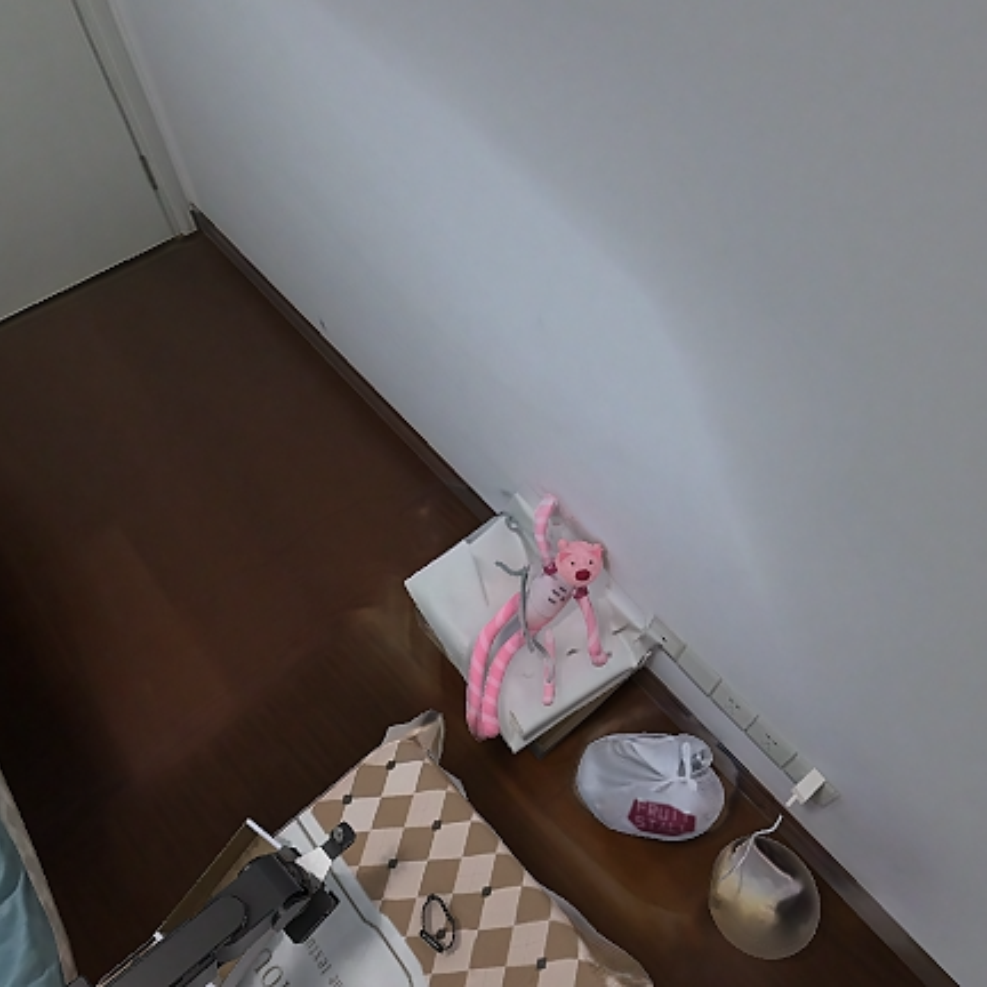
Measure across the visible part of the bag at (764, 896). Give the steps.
Actual size ≈ 19.7 cm
Edges: (725, 936), (800, 861)
Apparent size = √((800 - 725)² + (936 - 861)²) = 106 px
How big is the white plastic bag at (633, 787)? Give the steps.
Actual size ≈ 28.0 cm
Edges: (578, 787), (721, 787)
Apparent size = 721 - 578 = 143 px
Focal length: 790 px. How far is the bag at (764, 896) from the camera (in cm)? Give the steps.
Distance from the camera = focal length × actual size / apparent size = 790 × 19.7 / 106 = 146.8 cm
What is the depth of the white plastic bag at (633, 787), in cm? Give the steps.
Distance from the camera = focal length × actual size / apparent size = 790 × 28.0 / 143 = 154.7 cm
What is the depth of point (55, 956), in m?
1.099
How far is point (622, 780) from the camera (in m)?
1.525
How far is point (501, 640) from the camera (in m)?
1.651
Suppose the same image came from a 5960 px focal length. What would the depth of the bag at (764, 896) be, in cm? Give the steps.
Distance from the camera = focal length × actual size / apparent size = 5960 × 19.7 / 106 = 1107.7 cm
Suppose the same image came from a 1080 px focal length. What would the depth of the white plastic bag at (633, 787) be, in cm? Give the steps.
Distance from the camera = focal length × actual size / apparent size = 1080 × 28.0 / 143 = 211.5 cm
